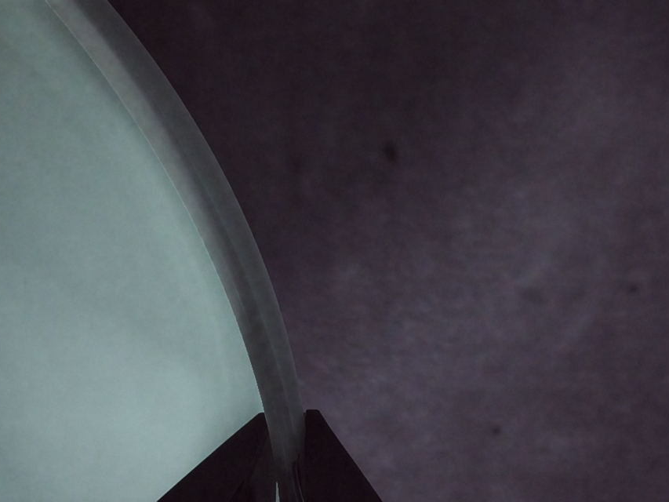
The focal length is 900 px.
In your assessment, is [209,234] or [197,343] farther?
[197,343]

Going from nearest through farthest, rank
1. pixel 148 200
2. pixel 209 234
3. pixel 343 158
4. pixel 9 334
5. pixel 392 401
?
1. pixel 209 234
2. pixel 148 200
3. pixel 9 334
4. pixel 343 158
5. pixel 392 401

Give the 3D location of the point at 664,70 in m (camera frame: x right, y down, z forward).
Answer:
(0.068, -0.037, 0.182)

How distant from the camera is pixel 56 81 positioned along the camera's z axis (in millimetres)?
133

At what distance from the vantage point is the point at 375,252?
0.22 meters

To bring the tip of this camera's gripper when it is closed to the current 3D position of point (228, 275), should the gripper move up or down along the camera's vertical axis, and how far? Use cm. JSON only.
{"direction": "up", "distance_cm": 2.7}

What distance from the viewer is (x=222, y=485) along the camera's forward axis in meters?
0.10

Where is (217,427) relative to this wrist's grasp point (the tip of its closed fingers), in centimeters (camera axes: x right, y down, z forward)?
(-1.3, -0.1, 1.6)

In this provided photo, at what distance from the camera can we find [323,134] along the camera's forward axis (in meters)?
0.21

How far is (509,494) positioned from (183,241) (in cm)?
13.7

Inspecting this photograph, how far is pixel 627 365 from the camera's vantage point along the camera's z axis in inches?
8.21

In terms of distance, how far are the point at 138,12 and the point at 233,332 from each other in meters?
0.11

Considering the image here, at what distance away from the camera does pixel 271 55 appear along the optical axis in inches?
8.31

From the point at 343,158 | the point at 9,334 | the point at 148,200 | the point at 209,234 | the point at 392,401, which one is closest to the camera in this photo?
the point at 209,234

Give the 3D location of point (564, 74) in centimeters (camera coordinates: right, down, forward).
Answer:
(4.9, -3.8, 19.0)

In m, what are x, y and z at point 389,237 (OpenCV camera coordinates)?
(0.013, -0.003, 0.218)

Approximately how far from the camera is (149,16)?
218 mm

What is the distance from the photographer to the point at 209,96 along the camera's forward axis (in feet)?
0.72

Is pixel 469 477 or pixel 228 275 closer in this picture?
pixel 228 275

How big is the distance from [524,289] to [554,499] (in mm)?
59

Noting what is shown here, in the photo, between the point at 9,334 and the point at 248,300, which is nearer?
the point at 248,300

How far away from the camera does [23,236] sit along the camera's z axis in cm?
14.7

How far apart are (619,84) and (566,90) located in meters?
0.01

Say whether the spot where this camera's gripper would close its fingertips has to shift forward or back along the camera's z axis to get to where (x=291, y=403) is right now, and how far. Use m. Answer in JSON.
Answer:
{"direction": "back", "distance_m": 0.018}

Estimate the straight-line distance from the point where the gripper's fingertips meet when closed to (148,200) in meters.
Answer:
0.04

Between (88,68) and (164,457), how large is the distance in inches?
2.64
